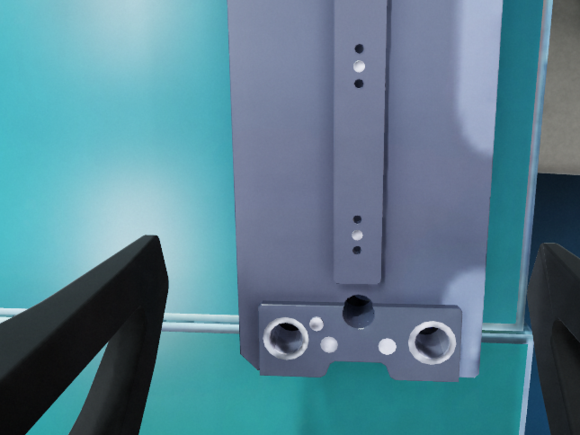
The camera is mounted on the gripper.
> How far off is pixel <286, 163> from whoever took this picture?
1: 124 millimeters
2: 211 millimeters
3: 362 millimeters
1
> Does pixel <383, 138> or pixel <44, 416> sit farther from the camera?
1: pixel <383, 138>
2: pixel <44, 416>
2
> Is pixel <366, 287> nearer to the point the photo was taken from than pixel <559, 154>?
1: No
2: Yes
2
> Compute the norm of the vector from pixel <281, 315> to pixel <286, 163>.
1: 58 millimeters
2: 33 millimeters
2
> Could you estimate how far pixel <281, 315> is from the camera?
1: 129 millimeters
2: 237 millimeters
1
